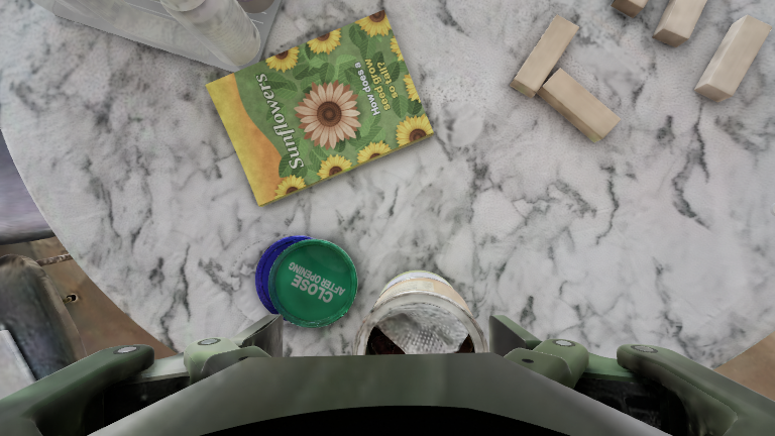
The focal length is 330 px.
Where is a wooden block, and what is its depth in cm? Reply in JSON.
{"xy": [568, 91], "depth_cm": 31.4}
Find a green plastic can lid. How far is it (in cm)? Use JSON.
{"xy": [303, 289], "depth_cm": 32.6}
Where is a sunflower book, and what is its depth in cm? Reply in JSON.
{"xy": [311, 94], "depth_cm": 32.9}
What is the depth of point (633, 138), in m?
0.324
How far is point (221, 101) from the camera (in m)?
0.329
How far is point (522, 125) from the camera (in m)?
0.331
